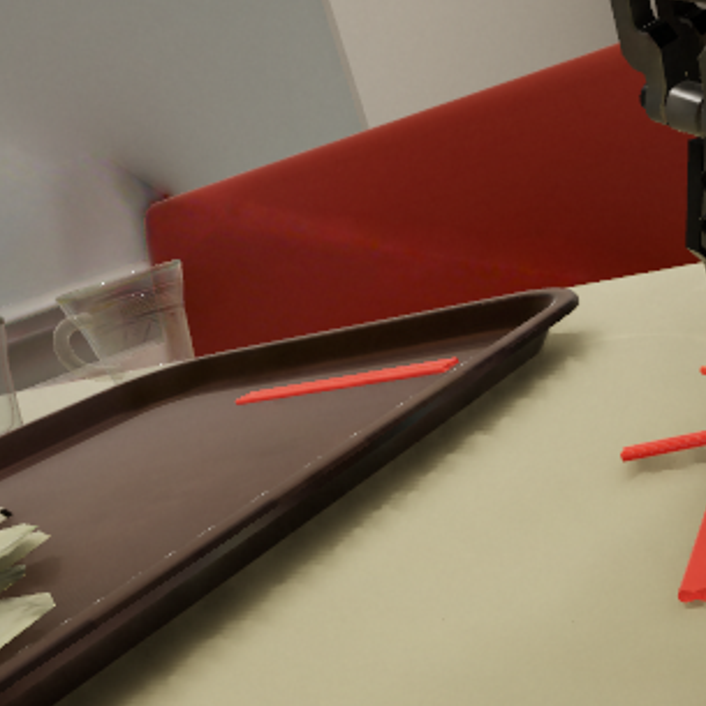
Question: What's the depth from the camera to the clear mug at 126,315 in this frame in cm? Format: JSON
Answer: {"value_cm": 66.5}

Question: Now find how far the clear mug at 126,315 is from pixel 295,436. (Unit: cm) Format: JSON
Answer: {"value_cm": 30.3}

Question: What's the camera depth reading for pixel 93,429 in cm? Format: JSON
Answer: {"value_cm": 55.5}

